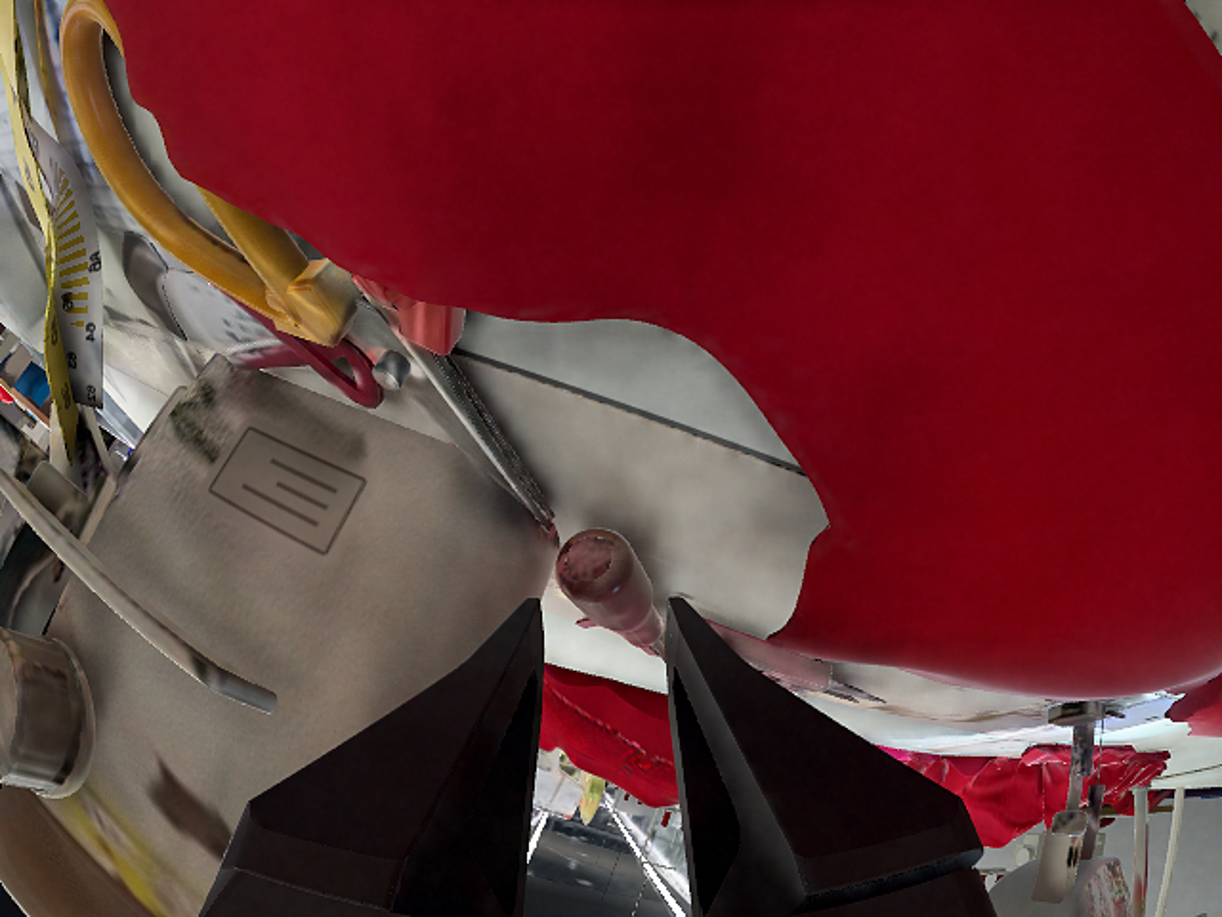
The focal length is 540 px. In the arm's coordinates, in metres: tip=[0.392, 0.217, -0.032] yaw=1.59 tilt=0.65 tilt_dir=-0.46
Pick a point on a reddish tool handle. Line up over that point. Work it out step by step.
Reddish tool handle: pixel (587, 564)
Where the gripper would land: (646, 499)
Gap right in the image ≈ -0.010 m
Gap up in the image ≈ -0.016 m
Image right, in the arm's axes = (cos(yaw), sin(yaw)) = (cos(1.59), sin(1.59)) = (-0.019, 1.000)
Image up, in the arm's axes = (-sin(yaw), cos(yaw)) = (-1.000, -0.019)
Move = gap right * image right + gap up * image up = -0.010 * (-0.019, 1.000) + (-0.016) * (-1.000, -0.019) = (0.016, -0.010) m
Goal = tip + move = (0.392, 0.217) + (0.016, -0.010) = (0.408, 0.207) m
Distance to move = sqrt(0.016^2 + (-0.010)^2) = 0.019 m
Already lined up (within 0.02 m)? 0.019 < 0.02, so yes
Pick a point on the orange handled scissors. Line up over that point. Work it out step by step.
Orange handled scissors: pixel (310, 308)
Where the gripper would land: (646, 499)
Gap right in the image ≈ -0.065 m
Gap up in the image ≈ 0.053 m
Image right, in the arm's axes = (cos(yaw), sin(yaw)) = (cos(1.59), sin(1.59)) = (-0.019, 1.000)
Image up, in the arm's axes = (-sin(yaw), cos(yaw)) = (-1.000, -0.019)
Move = gap right * image right + gap up * image up = -0.065 * (-0.019, 1.000) + 0.053 * (-1.000, -0.019) = (-0.052, -0.066) m
Goal = tip + move = (0.392, 0.217) + (-0.052, -0.066) = (0.340, 0.151) m
Distance to move = sqrt((-0.052)^2 + (-0.066)^2) = 0.084 m
Already lined up (within 0.02 m)? 0.084 >= 0.02, so no
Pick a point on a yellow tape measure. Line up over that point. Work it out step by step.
Yellow tape measure: pixel (77, 253)
Where the gripper would land: (646, 499)
Gap right in the image ≈ -0.167 m
Gap up in the image ≈ 0.065 m
Image right, in the arm's axes = (cos(yaw), sin(yaw)) = (cos(1.59), sin(1.59)) = (-0.019, 1.000)
Image up, in the arm's axes = (-sin(yaw), cos(yaw)) = (-1.000, -0.019)
Move = gap right * image right + gap up * image up = -0.167 * (-0.019, 1.000) + 0.065 * (-1.000, -0.019) = (-0.062, -0.168) m
Goal = tip + move = (0.392, 0.217) + (-0.062, -0.168) = (0.330, 0.049) m
Distance to move = sqrt((-0.062)^2 + (-0.168)^2) = 0.179 m
Already lined up (within 0.02 m)? 0.179 >= 0.02, so no
